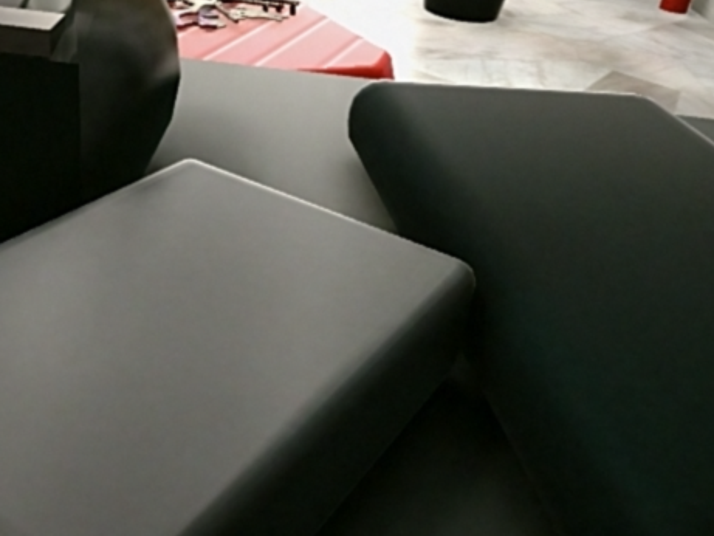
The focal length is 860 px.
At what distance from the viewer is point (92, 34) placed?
0.15 metres

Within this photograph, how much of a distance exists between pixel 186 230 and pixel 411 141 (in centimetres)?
7.4

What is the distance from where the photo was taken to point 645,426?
0.12 meters

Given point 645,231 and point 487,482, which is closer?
point 487,482

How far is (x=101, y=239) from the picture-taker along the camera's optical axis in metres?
0.14

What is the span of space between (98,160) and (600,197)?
103 millimetres

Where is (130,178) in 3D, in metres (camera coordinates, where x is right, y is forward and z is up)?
(-0.048, 0.182, 0.019)

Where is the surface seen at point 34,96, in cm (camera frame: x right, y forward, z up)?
(-5.6, 14.6, 3.0)

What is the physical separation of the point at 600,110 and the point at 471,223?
0.09 metres

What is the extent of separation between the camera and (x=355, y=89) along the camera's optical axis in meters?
0.30

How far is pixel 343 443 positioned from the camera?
0.12 meters

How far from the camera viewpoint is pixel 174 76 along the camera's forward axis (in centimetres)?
20.0

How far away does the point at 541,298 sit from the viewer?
14.6cm

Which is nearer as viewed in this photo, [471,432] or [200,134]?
[471,432]

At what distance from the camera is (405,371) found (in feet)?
0.42

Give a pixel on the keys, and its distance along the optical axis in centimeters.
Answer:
[284, 2], 87.0 centimeters

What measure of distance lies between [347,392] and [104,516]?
37 millimetres

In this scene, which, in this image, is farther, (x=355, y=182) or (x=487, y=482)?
(x=355, y=182)
